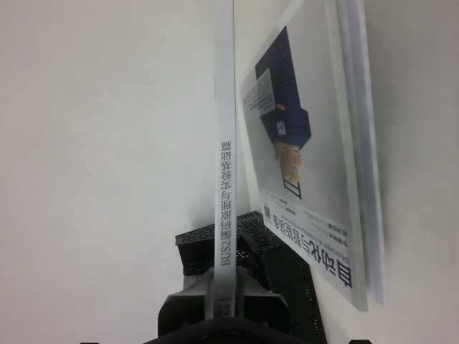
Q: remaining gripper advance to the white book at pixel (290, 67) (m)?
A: About 0.014m.
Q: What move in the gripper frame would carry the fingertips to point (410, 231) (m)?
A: 0.174m to the right, 0.040m up, 0.008m forward.
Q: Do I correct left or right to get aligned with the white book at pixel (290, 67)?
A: Right.
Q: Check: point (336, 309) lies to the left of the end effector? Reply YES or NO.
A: NO.
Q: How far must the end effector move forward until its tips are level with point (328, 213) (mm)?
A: About 16mm.
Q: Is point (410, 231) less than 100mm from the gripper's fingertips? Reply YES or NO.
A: NO.
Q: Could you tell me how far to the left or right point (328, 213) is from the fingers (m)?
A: 0.101m to the right.
